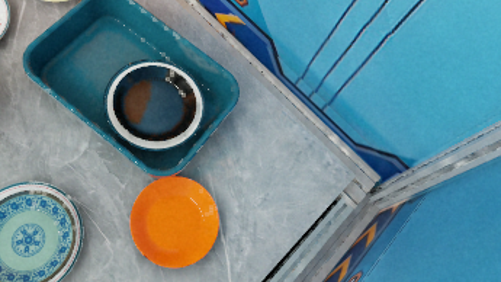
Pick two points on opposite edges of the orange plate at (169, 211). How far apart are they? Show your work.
True size ~ 14.7 cm
Opposite edges: (130, 221), (219, 221)
Size in pixels = 219 - 130 = 89 px
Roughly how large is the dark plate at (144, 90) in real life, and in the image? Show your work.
True size ~ 14.6 cm
Opposite edges: (113, 103), (196, 103)
Size in pixels = 196 - 113 = 83 px
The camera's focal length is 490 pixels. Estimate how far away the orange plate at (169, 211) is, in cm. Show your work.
Distance = focal length * true size / size in pixels = 490 * 14.7 / 89 = 80.9 cm
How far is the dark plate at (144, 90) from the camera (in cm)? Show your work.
Distance = focal length * true size / size in pixels = 490 * 14.6 / 83 = 86.2 cm
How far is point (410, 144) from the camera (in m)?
0.84
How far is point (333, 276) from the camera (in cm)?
85.2
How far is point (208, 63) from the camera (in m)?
0.91
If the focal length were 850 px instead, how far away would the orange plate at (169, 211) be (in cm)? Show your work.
Distance = focal length * true size / size in pixels = 850 * 14.7 / 89 = 140.4 cm
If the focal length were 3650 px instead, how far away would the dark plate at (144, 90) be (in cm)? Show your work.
Distance = focal length * true size / size in pixels = 3650 * 14.6 / 83 = 642.0 cm
